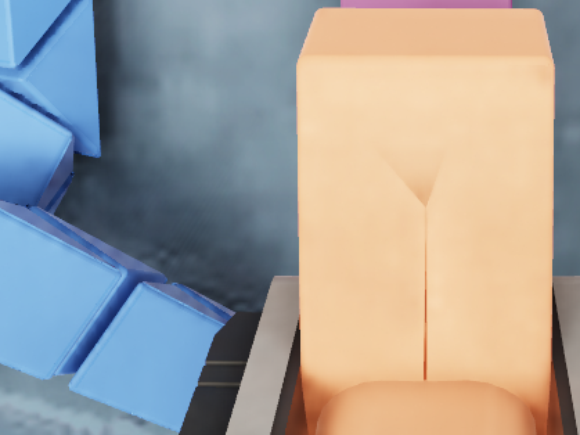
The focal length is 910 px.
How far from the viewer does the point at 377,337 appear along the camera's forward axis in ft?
0.365

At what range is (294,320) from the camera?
0.121 meters

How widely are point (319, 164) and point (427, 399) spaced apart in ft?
0.102

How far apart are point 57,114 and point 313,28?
0.080 m

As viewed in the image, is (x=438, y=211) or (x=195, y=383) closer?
(x=438, y=211)

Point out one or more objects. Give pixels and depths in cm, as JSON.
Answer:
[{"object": "orange block", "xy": [425, 179], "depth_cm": 10.9}]

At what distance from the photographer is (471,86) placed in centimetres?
10.8

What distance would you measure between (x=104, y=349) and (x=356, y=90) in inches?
3.43

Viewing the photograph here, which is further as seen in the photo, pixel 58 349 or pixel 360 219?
pixel 58 349

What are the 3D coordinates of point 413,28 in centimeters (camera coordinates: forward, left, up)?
(11.8, -1.6, 2.4)

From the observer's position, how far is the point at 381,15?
12.2 cm

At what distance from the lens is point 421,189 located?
109 mm

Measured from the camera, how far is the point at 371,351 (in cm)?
11.1

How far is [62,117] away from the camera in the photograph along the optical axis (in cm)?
18.6

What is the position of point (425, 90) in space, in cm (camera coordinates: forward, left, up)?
(10.9, -1.6, 1.5)

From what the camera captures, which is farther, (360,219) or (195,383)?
(195,383)

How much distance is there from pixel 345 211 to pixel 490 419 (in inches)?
1.19

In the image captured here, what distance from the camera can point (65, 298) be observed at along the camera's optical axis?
17.0 cm
